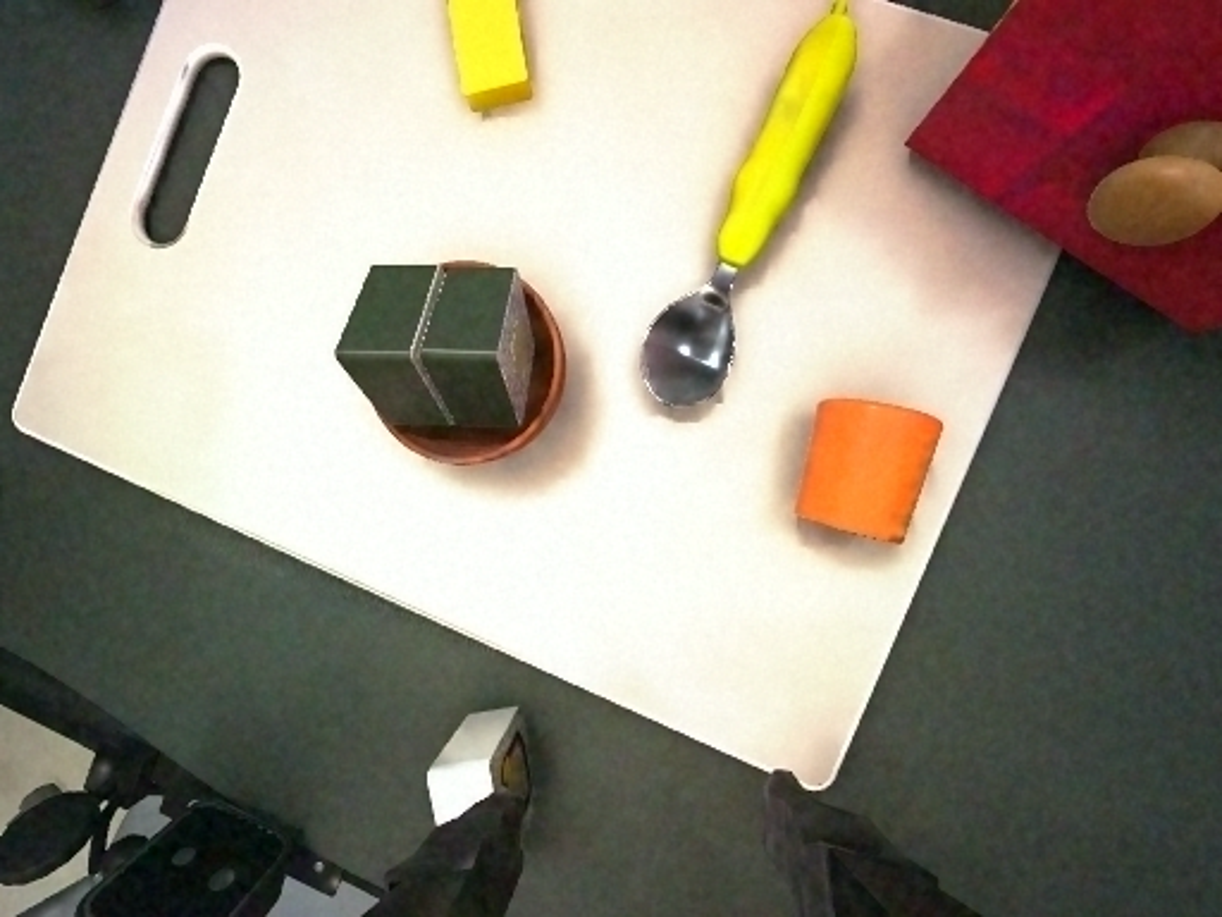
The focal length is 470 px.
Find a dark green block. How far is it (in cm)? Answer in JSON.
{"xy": [375, 333], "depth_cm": 12.7}
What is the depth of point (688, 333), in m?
0.172
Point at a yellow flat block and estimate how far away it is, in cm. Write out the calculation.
Position in the image: (492, 48)
Edges: (455, 57), (524, 46)
Apparent span = √((524 − 455)² + (57 − 46)²) = 70 px
Real span ≈ 2.6 cm
Depth = focal length × real span ÷ apparent span = 470 × 2.6 ÷ 70 = 17.5 cm
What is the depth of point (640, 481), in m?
0.175
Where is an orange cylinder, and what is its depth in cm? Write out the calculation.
Position in the image: (886, 483)
Edges: (851, 531), (882, 403)
Apparent span = √((882 − 851)² + (531 − 403)²) = 132 px
Real span ≈ 3.8 cm
Depth = focal length × real span ÷ apparent span = 470 × 3.8 ÷ 132 = 13.5 cm
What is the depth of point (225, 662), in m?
0.197
